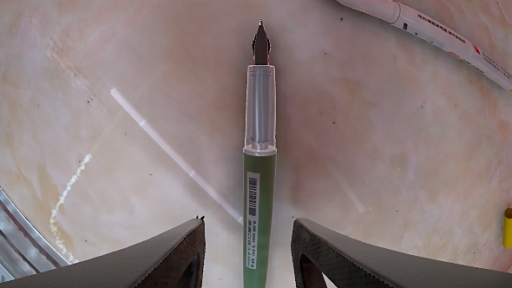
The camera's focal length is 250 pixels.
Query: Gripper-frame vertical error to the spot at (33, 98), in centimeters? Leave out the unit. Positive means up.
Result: +5.3
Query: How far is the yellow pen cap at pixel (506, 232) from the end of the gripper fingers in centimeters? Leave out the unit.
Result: 20.7
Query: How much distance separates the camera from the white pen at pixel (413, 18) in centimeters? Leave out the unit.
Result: 6.4
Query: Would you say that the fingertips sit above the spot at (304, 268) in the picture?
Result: yes
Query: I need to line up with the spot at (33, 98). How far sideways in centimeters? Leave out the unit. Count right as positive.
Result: -10.1
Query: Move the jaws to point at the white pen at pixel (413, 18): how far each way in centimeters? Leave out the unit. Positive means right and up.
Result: [+6.2, +8.1]
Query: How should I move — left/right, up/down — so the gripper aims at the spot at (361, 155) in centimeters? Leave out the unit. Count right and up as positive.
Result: [+4.7, +2.4]
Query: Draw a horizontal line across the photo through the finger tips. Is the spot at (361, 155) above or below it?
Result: above
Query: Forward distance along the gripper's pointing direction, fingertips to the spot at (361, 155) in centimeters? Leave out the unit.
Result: 1.6
